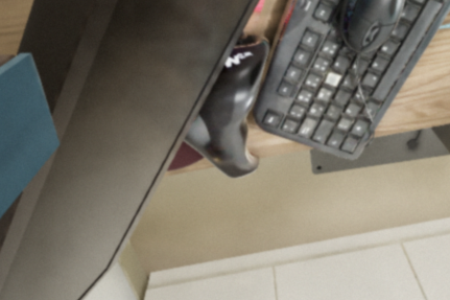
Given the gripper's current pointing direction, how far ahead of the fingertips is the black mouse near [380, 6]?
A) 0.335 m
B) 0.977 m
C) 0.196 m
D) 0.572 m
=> A)
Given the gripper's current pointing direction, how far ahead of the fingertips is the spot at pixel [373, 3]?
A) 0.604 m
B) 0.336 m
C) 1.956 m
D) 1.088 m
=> B)
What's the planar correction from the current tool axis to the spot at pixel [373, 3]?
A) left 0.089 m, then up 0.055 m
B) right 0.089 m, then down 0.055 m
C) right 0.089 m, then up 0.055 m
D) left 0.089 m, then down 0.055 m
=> B)
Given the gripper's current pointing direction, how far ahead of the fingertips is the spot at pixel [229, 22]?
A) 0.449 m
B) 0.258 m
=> B)
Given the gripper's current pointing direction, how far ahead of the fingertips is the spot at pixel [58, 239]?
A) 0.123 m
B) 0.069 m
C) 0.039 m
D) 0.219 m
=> A)
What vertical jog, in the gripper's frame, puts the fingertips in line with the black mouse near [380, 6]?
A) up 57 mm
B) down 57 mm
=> B)
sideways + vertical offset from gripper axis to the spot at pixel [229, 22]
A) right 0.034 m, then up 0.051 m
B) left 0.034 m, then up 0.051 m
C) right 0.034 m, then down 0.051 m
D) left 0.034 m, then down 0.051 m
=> D)
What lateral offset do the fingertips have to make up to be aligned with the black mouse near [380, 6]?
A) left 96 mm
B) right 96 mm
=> B)
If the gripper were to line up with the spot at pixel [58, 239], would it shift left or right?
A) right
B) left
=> B)
